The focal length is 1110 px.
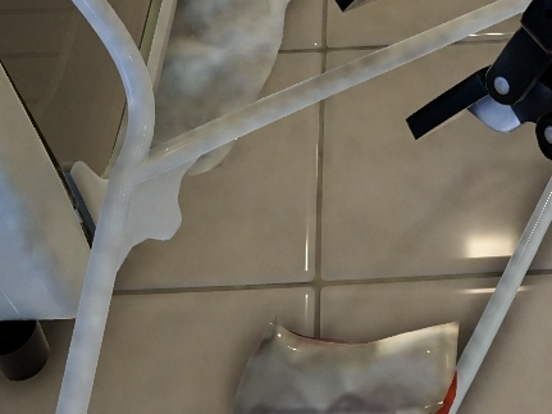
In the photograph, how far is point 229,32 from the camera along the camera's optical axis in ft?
1.495

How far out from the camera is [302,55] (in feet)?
1.493

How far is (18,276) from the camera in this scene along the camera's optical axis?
0.341 metres

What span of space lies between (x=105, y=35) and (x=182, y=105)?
172mm

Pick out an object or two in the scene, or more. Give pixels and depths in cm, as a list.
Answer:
- white plastic clothes hanger (153,183): 28.0 cm
- sauce packet (401,372): 35.6 cm

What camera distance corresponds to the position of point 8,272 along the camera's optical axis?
0.340m

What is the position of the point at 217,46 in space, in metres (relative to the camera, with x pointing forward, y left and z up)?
(0.454, 0.023, 0.065)

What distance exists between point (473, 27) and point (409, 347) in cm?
10.7

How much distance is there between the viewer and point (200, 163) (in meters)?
0.428

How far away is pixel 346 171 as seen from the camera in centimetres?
41.8

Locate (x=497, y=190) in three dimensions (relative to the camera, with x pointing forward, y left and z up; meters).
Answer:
(0.402, -0.081, 0.006)

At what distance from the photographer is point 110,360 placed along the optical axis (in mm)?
387

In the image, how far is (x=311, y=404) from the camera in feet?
1.179
